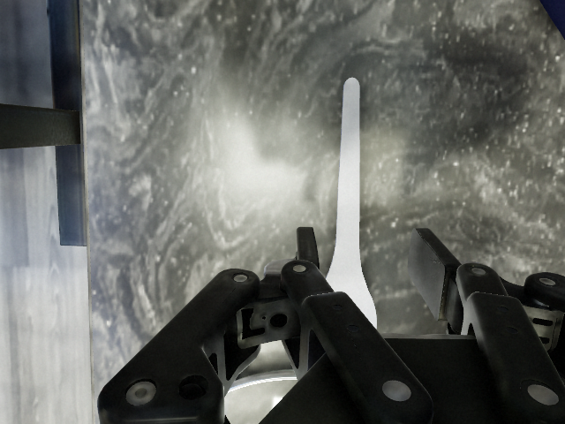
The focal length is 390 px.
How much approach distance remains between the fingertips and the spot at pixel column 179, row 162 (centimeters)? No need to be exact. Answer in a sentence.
For the fingertips to be even with the spot at pixel column 179, row 162, the arm must advance 4 centimeters.
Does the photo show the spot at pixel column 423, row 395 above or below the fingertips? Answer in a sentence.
In the photo, the spot at pixel column 423, row 395 is below the fingertips.
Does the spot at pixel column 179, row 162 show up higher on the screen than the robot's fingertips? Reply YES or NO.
YES.
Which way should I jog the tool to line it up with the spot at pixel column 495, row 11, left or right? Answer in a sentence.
Compared with the jaws, the spot at pixel column 495, row 11 is off to the right.
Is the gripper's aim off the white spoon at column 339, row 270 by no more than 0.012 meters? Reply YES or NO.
NO
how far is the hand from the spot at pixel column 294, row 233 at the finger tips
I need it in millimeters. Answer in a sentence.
From the fingertips, the distance to the spot at pixel column 294, row 233 comes to 45 millimeters.
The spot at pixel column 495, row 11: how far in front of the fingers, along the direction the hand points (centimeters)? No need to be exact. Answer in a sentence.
Depth-wise, along the approach, the spot at pixel column 495, row 11 lies in front of the fingers by 5 centimeters.
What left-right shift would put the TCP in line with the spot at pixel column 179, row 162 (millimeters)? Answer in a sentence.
Taken left-right from the claw, the spot at pixel column 179, row 162 is located 86 millimeters left.
